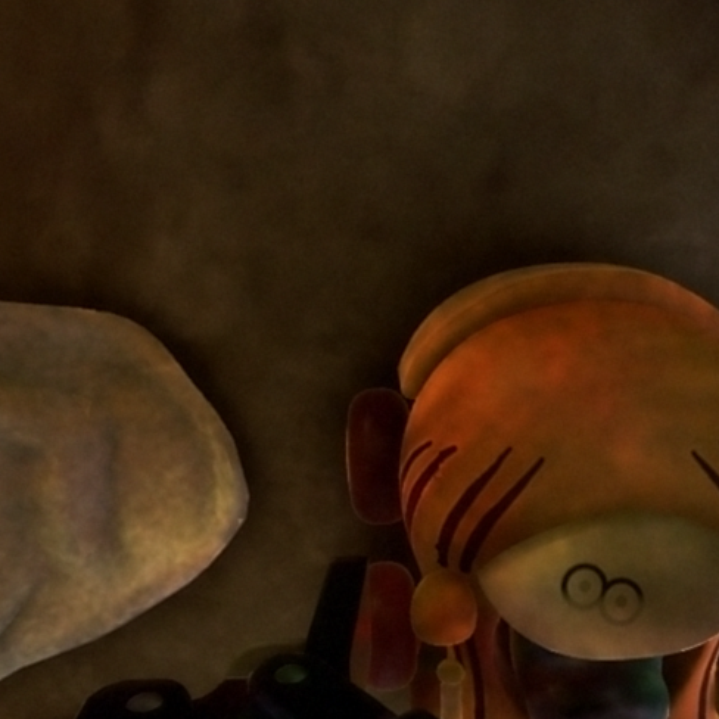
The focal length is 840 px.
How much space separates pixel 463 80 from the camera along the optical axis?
183 mm

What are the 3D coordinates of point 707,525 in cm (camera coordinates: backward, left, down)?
(-14.2, -6.2, 3.0)

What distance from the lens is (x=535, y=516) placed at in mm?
143

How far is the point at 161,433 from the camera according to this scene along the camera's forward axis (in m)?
0.195

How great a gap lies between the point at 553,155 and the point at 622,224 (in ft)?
0.072

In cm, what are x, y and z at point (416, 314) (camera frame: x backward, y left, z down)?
(-19.4, -1.4, -1.0)

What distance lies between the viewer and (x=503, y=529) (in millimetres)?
144

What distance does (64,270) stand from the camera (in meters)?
0.194

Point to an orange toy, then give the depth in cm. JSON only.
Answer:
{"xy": [523, 485], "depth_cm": 14.3}

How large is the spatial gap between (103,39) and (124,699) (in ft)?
0.439

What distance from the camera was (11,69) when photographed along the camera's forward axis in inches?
7.30

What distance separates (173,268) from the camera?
0.635ft

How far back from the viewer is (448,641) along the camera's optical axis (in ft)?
0.474
